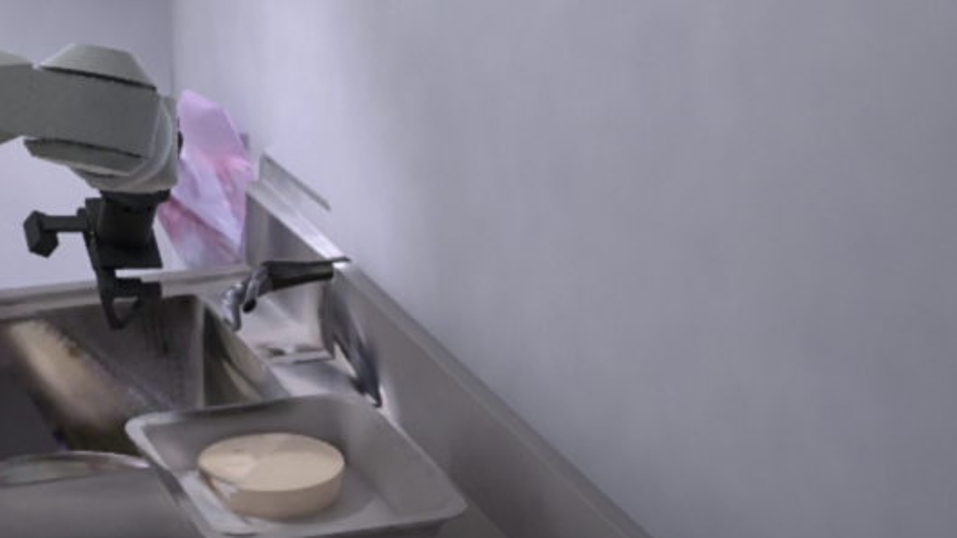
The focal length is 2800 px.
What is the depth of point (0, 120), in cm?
238.8
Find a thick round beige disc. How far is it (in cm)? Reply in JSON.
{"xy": [240, 464], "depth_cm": 289.2}
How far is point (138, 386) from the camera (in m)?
3.523
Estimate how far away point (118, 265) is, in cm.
289.8
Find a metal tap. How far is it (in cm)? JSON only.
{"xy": [296, 276], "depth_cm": 326.0}
